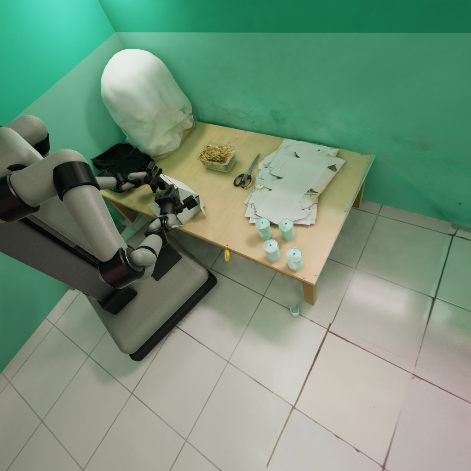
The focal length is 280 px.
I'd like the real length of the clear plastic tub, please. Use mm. Around 183 mm.
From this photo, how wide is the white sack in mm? Around 335 mm.
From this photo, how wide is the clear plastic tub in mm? Around 124 mm.
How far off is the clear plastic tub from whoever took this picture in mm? Around 1281 mm.
